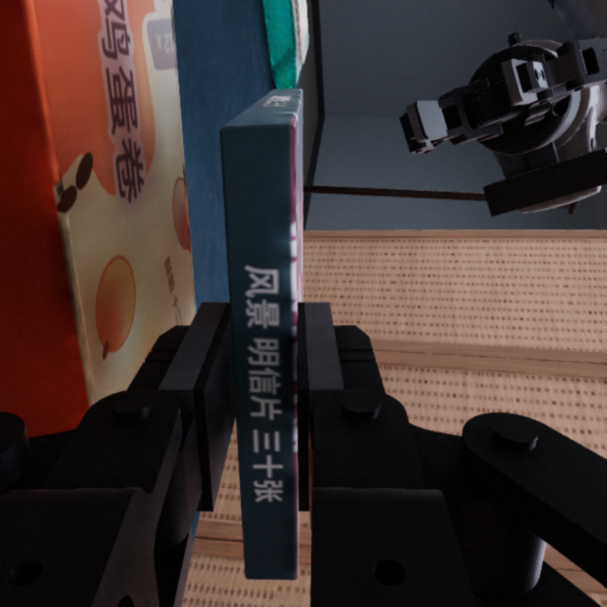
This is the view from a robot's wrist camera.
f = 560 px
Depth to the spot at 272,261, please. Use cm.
9.6
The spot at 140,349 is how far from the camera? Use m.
0.183
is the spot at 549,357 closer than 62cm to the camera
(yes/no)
No.
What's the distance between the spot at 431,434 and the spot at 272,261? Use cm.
3.9
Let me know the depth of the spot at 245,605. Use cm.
96.0
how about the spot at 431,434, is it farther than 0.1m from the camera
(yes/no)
No.
